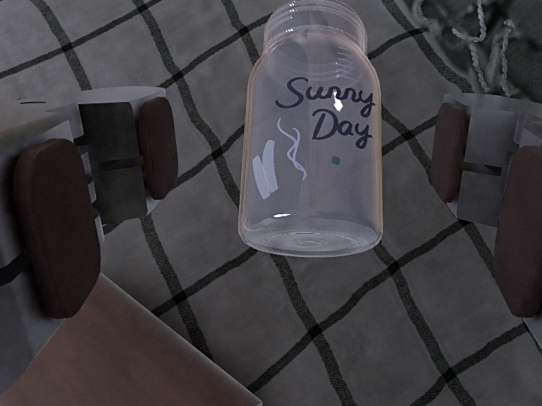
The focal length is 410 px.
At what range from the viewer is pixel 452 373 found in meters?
0.202

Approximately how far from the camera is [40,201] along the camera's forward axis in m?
0.069

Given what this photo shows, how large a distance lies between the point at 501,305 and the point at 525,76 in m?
0.136

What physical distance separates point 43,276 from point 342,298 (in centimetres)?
17.3

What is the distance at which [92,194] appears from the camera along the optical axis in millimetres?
110

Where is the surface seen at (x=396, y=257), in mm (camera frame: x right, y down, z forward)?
(72, 31, 225)

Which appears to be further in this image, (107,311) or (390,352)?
(390,352)

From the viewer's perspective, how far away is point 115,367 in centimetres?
16.1

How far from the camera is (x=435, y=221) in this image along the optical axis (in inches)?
9.07

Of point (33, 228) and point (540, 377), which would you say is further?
point (540, 377)

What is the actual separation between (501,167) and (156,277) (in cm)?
18.8

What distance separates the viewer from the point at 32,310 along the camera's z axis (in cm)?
7.0

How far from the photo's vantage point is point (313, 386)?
0.684 ft

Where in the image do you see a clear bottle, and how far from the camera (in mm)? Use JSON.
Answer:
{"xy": [336, 189], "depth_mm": 171}

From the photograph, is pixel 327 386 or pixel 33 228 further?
pixel 327 386

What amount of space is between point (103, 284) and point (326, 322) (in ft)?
0.359

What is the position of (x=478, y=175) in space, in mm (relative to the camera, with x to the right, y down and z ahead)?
(60, -8, 111)

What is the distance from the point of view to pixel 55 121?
0.083 m
